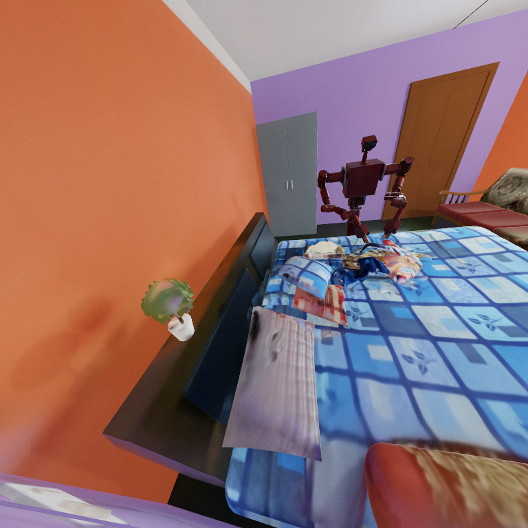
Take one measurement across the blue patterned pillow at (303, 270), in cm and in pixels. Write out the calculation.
Actual size ≈ 33.3 cm
Edges: (286, 262), (327, 283)
Size in pixels = √((327 − 286)² + (283 − 262)²) = 46 px
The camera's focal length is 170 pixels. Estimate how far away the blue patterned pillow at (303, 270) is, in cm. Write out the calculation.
Depth = focal length × actual size ÷ size in pixels = 170 × 33.3 ÷ 46 = 123.1 cm
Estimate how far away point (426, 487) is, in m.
0.449
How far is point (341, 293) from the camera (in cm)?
115.5
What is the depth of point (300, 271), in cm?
117.0
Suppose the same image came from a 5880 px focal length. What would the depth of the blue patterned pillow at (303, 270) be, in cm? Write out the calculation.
Depth = focal length × actual size ÷ size in pixels = 5880 × 33.3 ÷ 46 = 4256.6 cm
